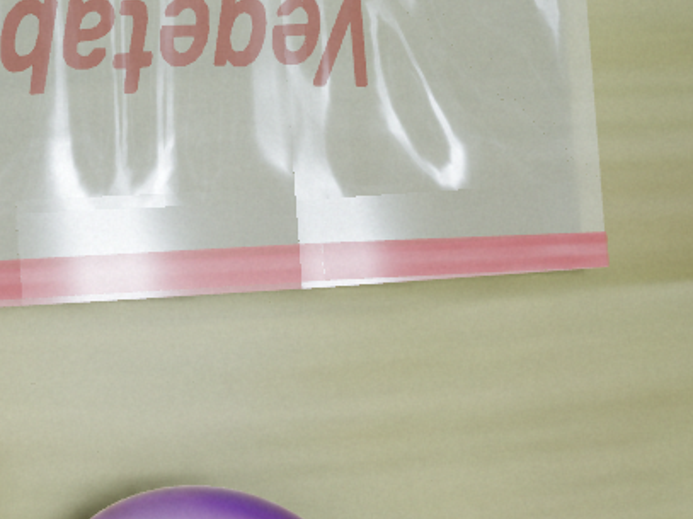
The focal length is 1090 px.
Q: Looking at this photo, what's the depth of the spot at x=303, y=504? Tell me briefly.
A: 0.303 m, roughly.
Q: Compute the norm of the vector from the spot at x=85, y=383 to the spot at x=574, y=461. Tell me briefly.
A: roughly 0.145 m
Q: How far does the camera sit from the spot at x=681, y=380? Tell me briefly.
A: 0.343 m or so.
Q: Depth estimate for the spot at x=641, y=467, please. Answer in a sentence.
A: The depth is 0.336 m.
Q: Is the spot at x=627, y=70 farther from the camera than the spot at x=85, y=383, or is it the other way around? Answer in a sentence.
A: I think the spot at x=627, y=70.
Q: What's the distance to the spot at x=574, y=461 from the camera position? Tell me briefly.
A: Looks like 0.330 m.
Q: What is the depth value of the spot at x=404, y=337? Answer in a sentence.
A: It's about 0.318 m away.
